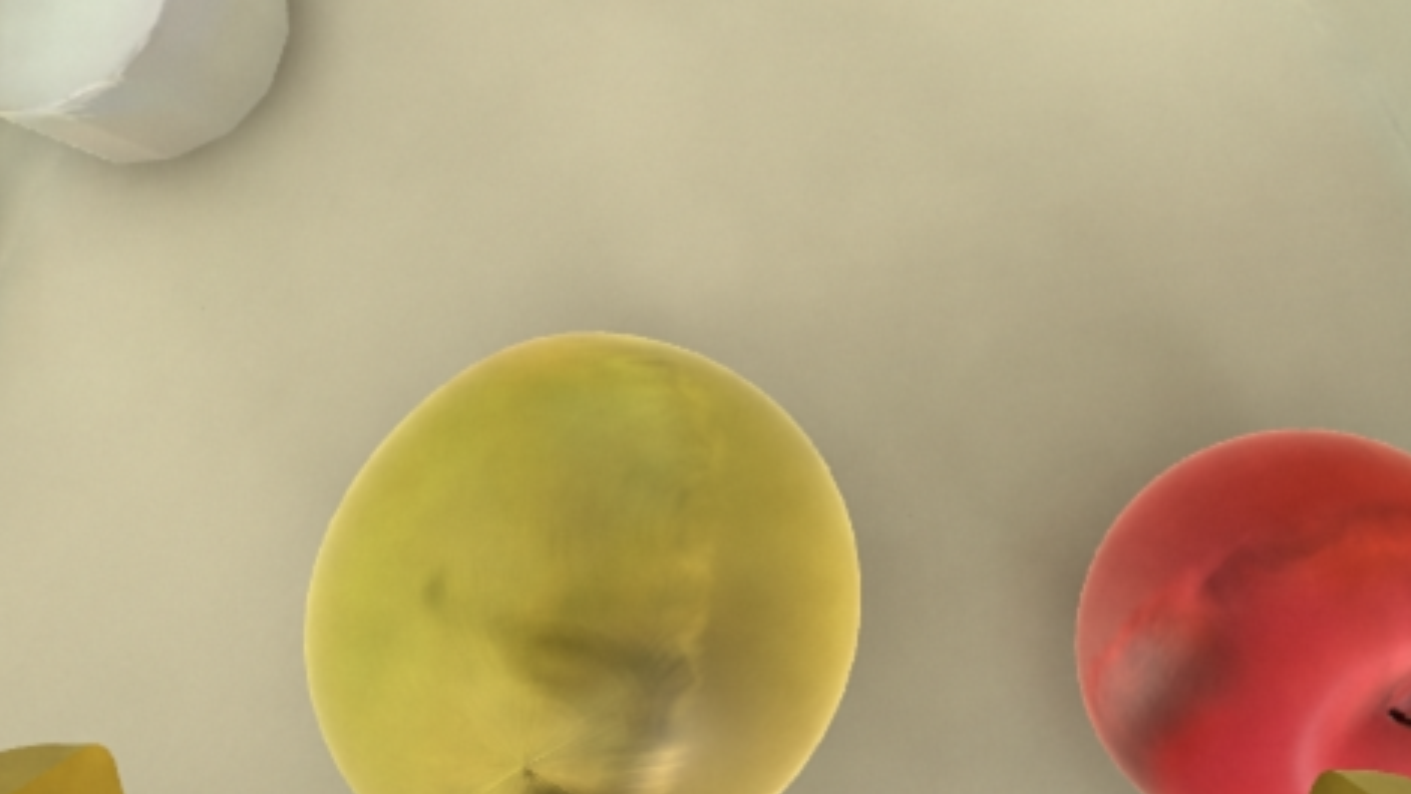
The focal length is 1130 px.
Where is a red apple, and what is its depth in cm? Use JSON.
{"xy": [1304, 597], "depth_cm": 17.0}
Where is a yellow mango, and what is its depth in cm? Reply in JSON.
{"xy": [564, 600], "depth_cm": 14.4}
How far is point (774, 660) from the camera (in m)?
0.157
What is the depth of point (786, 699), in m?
0.161
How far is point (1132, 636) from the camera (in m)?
0.186
